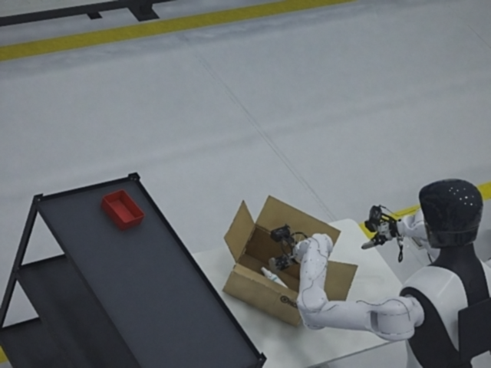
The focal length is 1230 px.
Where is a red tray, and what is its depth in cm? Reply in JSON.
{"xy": [123, 218], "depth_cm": 396.6}
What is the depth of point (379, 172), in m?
6.292
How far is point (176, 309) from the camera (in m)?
3.774
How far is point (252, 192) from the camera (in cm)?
586.6
